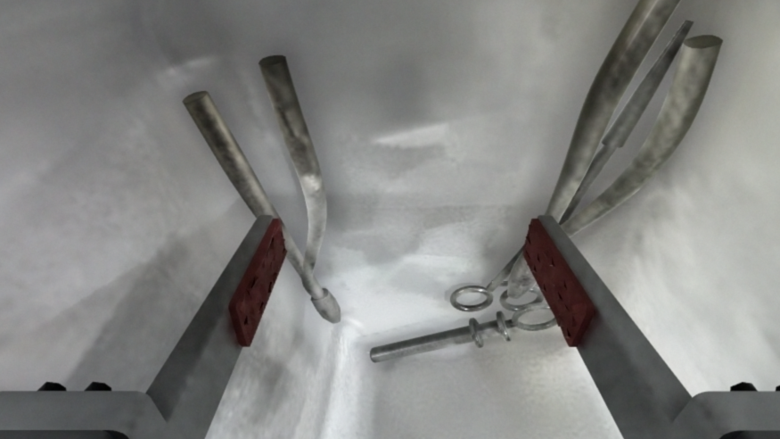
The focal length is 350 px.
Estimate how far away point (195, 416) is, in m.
0.072
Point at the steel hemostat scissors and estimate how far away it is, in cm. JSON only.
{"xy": [613, 134], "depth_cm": 12.2}
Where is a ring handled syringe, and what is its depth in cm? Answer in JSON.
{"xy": [423, 343], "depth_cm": 22.6}
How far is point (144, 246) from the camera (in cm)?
9.8
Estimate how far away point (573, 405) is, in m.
0.207
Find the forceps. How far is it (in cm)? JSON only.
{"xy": [245, 183], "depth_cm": 13.4}
